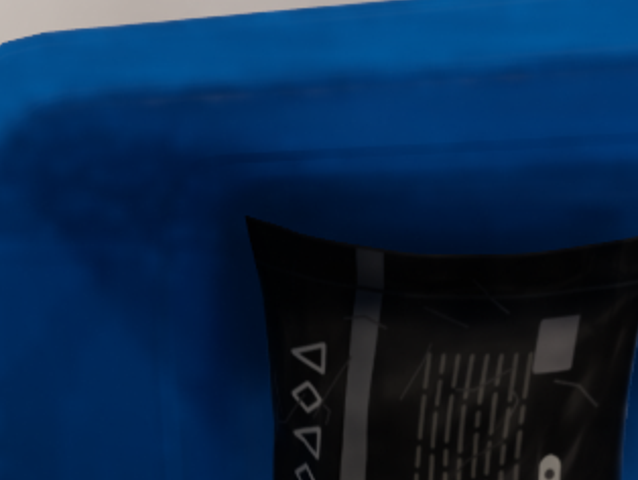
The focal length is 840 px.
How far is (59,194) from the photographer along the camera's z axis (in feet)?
0.494

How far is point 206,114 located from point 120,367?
5.8 centimetres

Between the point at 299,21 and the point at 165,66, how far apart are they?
21 mm

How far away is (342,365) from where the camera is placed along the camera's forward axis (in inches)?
6.61

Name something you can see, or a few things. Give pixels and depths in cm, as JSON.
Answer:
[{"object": "package", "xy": [488, 442], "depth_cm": 15.3}]

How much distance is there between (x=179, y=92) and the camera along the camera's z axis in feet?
0.406

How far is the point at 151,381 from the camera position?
0.175 metres

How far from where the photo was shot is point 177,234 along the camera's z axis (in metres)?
0.181

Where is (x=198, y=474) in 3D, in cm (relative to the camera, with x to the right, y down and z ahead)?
(-2.6, 5.1, 18.7)

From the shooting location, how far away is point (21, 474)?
145mm

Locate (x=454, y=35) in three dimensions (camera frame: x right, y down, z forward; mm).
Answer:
(18, -27, 110)

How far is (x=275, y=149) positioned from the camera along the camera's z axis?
164 millimetres

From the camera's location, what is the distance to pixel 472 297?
0.166 meters
